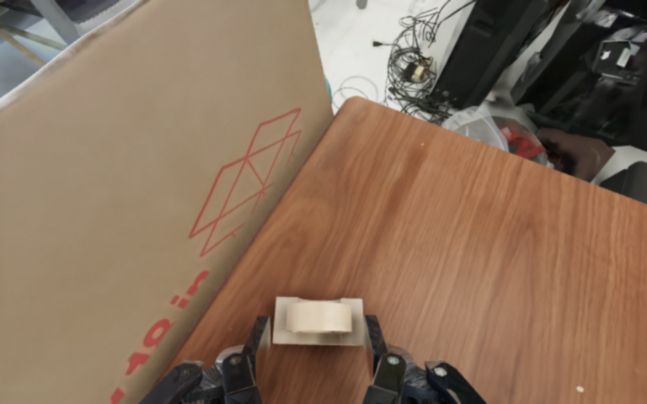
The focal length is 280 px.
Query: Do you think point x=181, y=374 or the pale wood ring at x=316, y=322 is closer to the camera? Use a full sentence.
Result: Weighing point x=181, y=374 against the pale wood ring at x=316, y=322 for camera distance, the nearer is point x=181, y=374.
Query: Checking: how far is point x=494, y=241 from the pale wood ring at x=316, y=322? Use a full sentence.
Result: Taking depth into account, point x=494, y=241 and the pale wood ring at x=316, y=322 are 7.1 inches apart.
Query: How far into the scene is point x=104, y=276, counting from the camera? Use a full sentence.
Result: From the lens, point x=104, y=276 is about 6.4 inches away.
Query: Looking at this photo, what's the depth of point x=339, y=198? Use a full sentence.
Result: In camera coordinates, point x=339, y=198 has a depth of 10.5 inches.
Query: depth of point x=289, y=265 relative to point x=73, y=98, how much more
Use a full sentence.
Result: Subtracting the depth of point x=73, y=98 from that of point x=289, y=265 gives 4.4 inches.
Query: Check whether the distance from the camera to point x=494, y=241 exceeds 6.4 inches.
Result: yep
